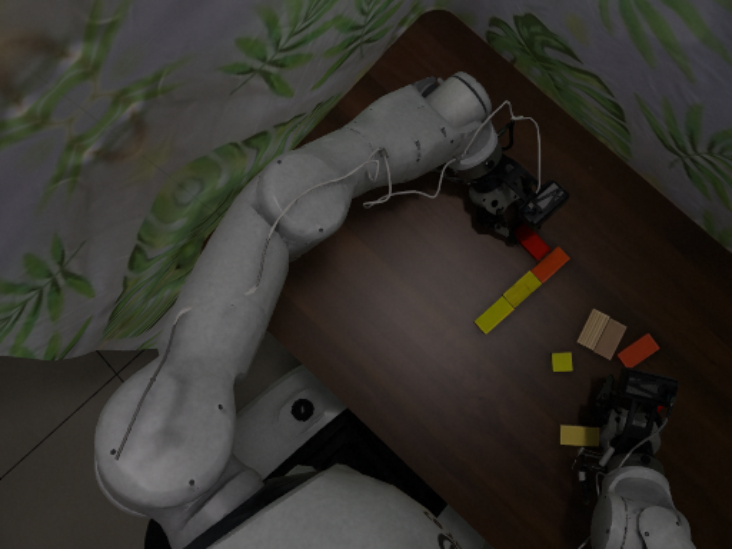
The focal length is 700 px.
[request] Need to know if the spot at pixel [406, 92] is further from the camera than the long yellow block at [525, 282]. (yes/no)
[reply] no
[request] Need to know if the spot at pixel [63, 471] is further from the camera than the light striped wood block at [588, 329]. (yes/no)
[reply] yes
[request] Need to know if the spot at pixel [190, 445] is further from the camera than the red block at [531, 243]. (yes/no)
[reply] no
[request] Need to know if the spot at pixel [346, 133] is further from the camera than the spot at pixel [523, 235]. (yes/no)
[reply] no
